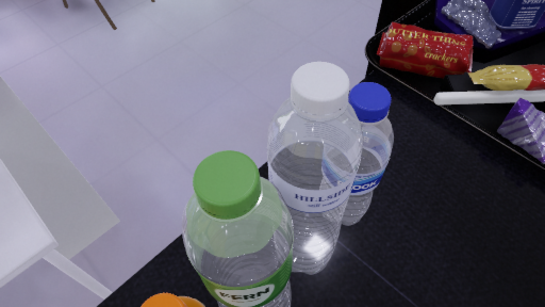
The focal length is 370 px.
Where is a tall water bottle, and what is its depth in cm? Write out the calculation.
Position in the image: (237, 248)
Endpoints: (183, 241), (292, 241)
Size in pixels = 292 - 183 = 109 px
Real size ≈ 5.8 cm
Depth = focal length × real size / size in pixels = 370 × 5.8 / 109 = 19.7 cm
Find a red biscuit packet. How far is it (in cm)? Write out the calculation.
Position in the image: (416, 51)
Endpoints: (380, 43), (472, 59)
Size in pixels = √((472 - 380)² + (59 - 43)²) = 93 px
Real size ≈ 12.4 cm
Depth = focal length × real size / size in pixels = 370 × 12.4 / 93 = 49.3 cm
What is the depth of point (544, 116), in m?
0.430
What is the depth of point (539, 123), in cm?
42.8
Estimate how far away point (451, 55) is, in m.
0.490
